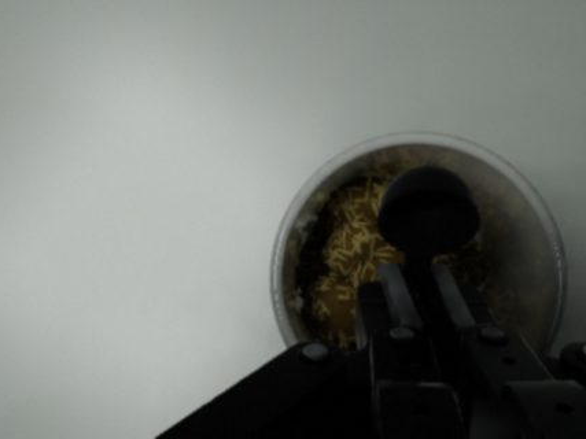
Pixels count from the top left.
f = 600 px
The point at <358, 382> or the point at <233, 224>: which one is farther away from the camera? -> The point at <233, 224>
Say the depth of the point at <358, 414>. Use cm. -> 11.7 cm
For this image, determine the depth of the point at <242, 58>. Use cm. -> 28.3 cm
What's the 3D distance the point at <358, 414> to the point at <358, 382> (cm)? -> 0.7 cm
